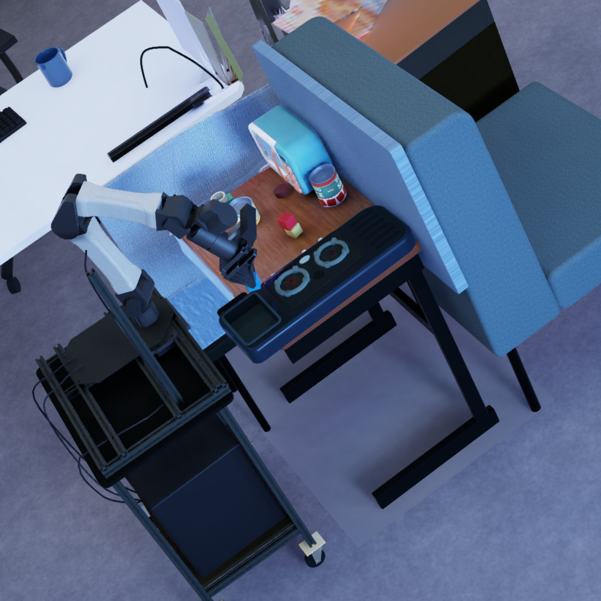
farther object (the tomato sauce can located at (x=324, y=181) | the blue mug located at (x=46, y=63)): the blue mug
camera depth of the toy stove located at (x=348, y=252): 3.27m
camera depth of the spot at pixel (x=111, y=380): 3.40m
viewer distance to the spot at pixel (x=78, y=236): 3.19m
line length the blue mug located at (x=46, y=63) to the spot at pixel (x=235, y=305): 1.34m
